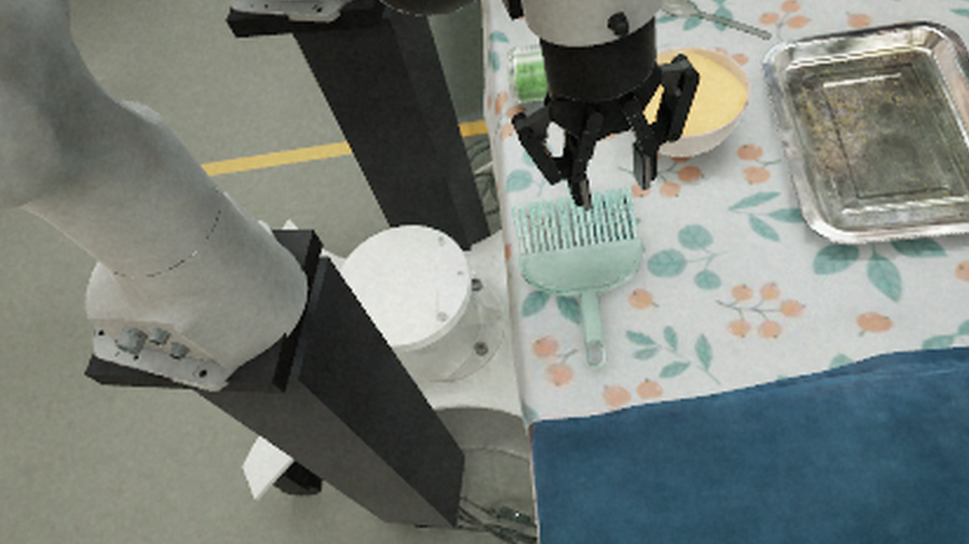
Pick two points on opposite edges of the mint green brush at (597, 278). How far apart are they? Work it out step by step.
Actual span ≈ 9.4 cm
Edge pixels: (534, 288), (635, 273)
Span in the image = sqrt((635 - 534)^2 + (288 - 273)^2) = 102 px
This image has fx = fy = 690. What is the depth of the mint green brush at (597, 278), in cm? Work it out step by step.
Distance = focal length * actual span / span in the image = 690 * 9.4 / 102 = 63.6 cm
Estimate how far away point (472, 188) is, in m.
1.353
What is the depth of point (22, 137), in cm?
34.0
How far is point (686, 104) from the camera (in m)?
0.501
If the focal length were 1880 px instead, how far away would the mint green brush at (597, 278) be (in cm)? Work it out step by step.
Distance = focal length * actual span / span in the image = 1880 * 9.4 / 102 = 173.3 cm
